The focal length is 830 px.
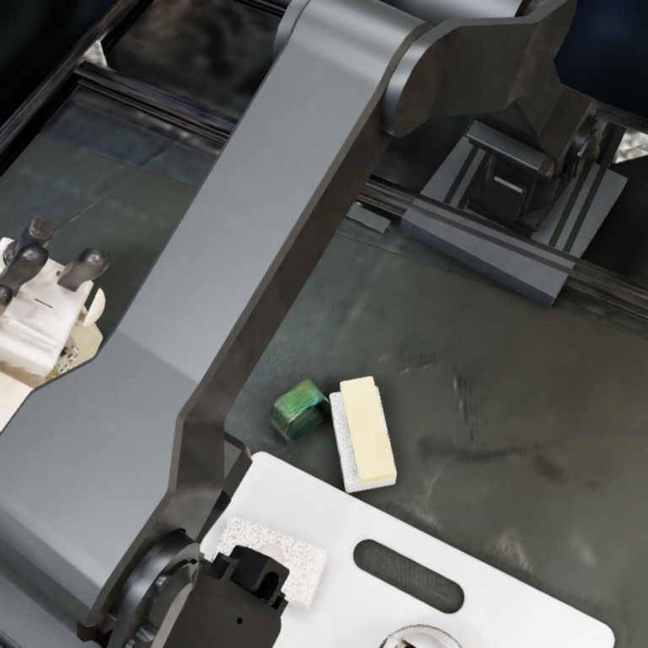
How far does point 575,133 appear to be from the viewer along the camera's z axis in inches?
21.90

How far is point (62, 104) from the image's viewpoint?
2.554ft

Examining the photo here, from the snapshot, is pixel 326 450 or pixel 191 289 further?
pixel 326 450

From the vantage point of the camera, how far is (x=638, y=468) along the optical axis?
1.988 feet

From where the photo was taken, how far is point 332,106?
0.265 meters

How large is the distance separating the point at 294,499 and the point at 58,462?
1.135 feet

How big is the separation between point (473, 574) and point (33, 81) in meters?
0.584

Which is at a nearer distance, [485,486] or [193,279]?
[193,279]

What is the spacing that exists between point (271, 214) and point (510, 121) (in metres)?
0.289

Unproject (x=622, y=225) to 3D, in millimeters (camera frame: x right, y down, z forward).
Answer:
(254, -84, 708)

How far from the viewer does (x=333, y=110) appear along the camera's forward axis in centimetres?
26.5

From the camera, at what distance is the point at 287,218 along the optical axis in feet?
0.865

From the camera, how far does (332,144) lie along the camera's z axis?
263 millimetres

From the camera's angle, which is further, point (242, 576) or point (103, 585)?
point (242, 576)

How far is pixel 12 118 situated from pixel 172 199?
168 millimetres

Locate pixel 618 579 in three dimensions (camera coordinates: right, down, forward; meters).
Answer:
(0.201, 0.175, 0.569)

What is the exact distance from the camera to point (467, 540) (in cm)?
58.3
